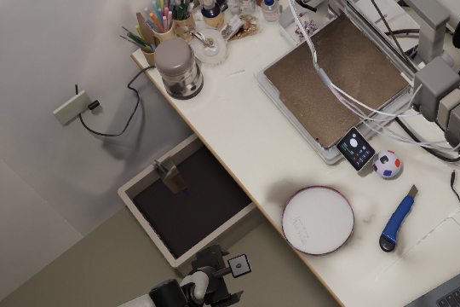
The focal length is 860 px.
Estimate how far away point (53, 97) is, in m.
2.217
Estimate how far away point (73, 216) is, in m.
2.763
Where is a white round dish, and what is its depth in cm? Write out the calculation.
Position in the image: (315, 229)
Opposite edges: (282, 220), (354, 220)
Size in the image = 354 - 282 = 72 px
Real size ≈ 17.3 cm
Depth = focal length * real size / size in the image = 860 * 17.3 / 72 = 206.6 cm
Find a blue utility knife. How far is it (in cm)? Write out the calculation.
Position in the image: (393, 222)
Opposite edges: (383, 251), (408, 192)
Size in the image = sqrt((408 - 383)^2 + (251 - 192)^2) = 64 px
Real size ≈ 15.8 cm
Depth = focal length * real size / size in the image = 860 * 15.8 / 64 = 212.3 cm
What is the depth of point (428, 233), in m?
2.027
